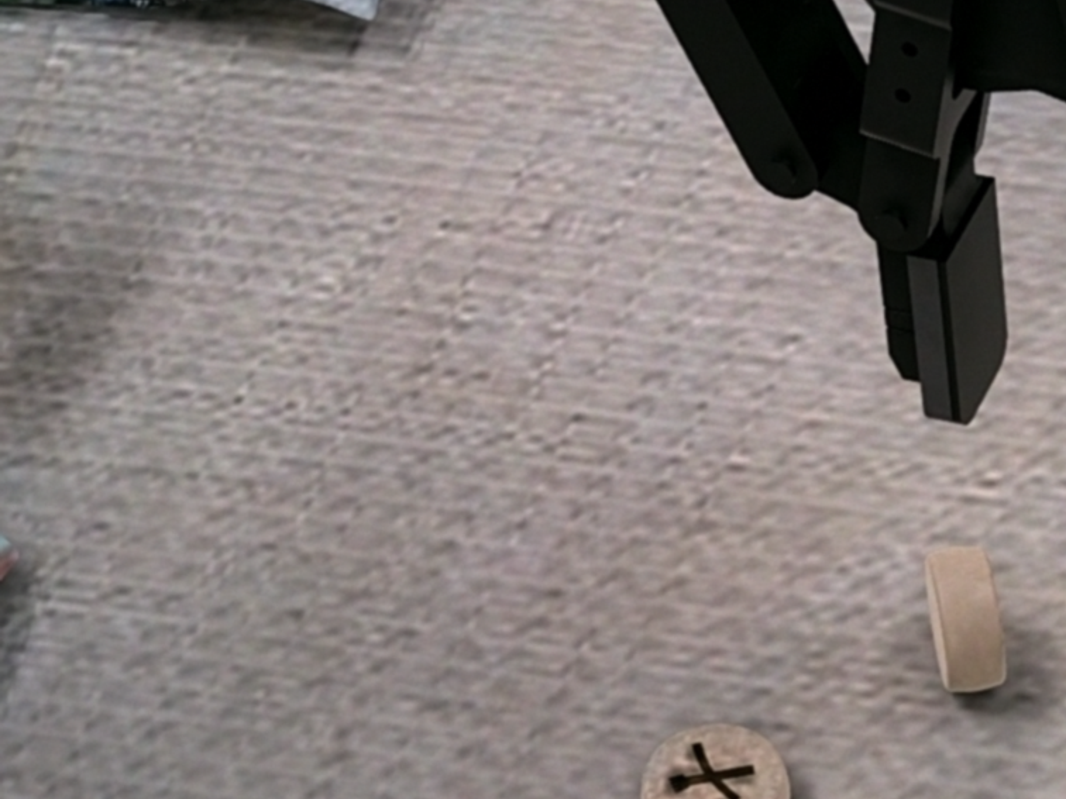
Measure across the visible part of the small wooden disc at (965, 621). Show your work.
Physical size ≈ 2.5 cm
Edges: (955, 547), (975, 690)
Apparent size = sqrt((975 - 955)^2 + (690 - 547)^2) = 144 px
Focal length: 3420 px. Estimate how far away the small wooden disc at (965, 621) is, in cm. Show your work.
Distance from the camera = focal length * physical size / apparent size = 3420 * 2.5 / 144 = 59.4 cm
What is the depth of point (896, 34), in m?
0.497
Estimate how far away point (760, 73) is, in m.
0.521
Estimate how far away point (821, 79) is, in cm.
53.9
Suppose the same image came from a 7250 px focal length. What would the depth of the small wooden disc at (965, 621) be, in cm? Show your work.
Distance from the camera = focal length * physical size / apparent size = 7250 * 2.5 / 144 = 125.9 cm
